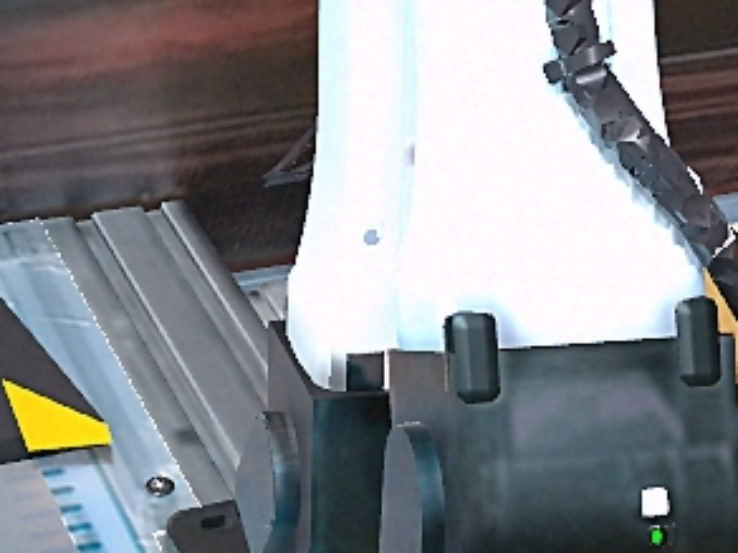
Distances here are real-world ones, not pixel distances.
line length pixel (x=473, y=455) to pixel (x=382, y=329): 14.0 cm
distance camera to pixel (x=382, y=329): 66.8 cm
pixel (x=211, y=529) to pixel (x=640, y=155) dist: 35.1 cm
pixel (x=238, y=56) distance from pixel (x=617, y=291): 50.1 cm
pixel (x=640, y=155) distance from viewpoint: 53.2 cm
